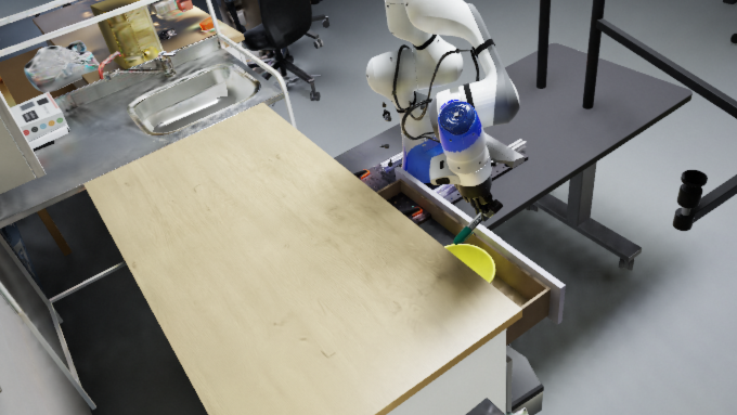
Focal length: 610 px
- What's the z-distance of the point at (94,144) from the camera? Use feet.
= 6.9
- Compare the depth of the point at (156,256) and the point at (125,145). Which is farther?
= point at (125,145)
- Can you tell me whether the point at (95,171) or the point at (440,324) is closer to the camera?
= point at (440,324)
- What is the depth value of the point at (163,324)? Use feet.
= 4.6
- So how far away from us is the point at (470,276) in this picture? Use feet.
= 4.6
